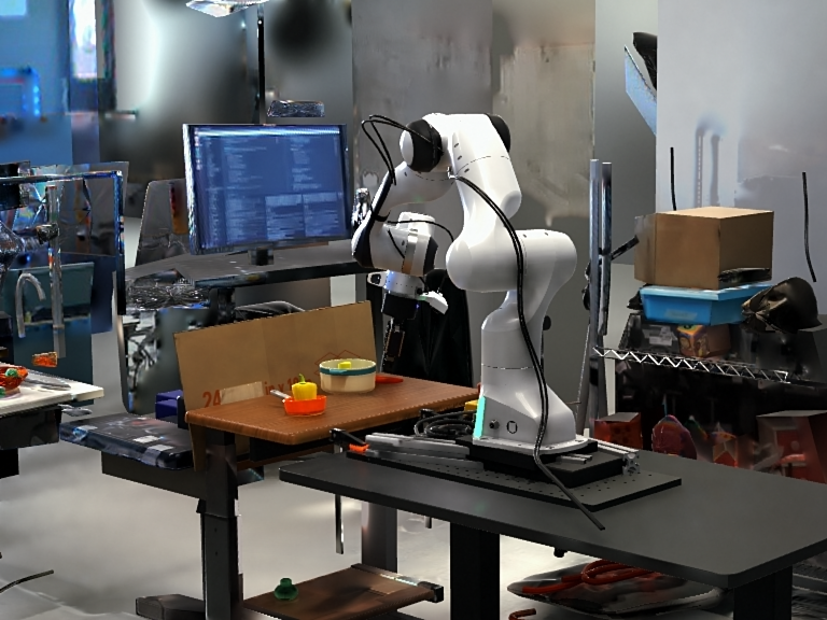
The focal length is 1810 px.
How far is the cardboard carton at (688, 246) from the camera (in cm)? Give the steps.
Actual size ≈ 33.5 cm
Opposite edges: (634, 245), (771, 250)
Size in pixels = √((771 − 634)² + (250 − 245)²) = 137 px
Distance from the camera = focal length × actual size ÷ size in pixels = 1810 × 33.5 ÷ 137 = 442.6 cm
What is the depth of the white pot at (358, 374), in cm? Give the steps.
Actual size ≈ 11.9 cm
Opposite edges: (320, 376), (375, 376)
Size in pixels = 375 − 320 = 55 px
Distance from the camera = focal length × actual size ÷ size in pixels = 1810 × 11.9 ÷ 55 = 391.6 cm
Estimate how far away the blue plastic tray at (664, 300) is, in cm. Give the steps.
Actual size ≈ 8.3 cm
Opposite edges: (707, 289), (707, 326)
Size in pixels = 326 − 289 = 37 px
Distance from the camera = focal length × actual size ÷ size in pixels = 1810 × 8.3 ÷ 37 = 406.0 cm
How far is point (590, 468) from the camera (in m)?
3.225
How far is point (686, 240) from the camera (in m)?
4.213
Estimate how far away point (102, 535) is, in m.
5.034
